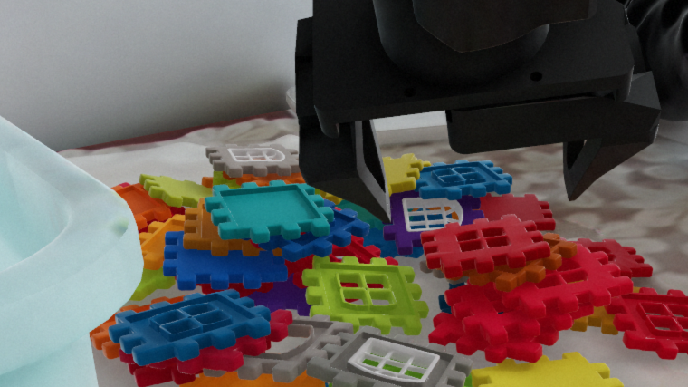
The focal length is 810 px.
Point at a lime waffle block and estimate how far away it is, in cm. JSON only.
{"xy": [398, 300], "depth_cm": 38.1}
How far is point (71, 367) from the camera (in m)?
0.168
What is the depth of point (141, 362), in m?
0.290
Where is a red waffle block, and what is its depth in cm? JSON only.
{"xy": [495, 239], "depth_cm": 38.1}
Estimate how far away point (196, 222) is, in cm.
39.8
